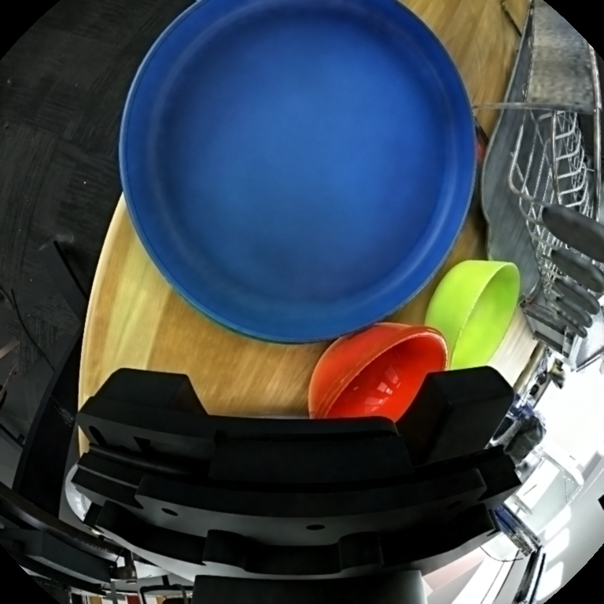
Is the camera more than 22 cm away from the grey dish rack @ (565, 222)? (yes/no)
no
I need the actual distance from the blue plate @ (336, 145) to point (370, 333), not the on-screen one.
~10.1 cm
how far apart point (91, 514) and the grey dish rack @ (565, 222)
~22.7 cm
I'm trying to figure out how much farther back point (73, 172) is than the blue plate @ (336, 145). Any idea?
~42.9 cm
